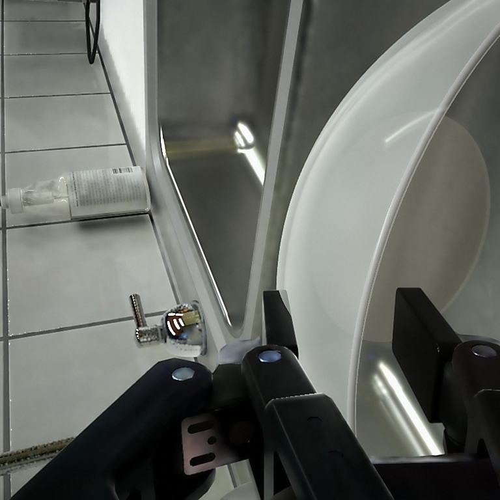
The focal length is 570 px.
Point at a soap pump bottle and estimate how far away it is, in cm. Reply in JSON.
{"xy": [50, 198], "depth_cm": 75.4}
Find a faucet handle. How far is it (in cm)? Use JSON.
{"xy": [146, 333], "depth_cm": 55.3}
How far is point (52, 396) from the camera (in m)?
0.589
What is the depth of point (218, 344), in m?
0.521
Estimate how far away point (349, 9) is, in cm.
28.4
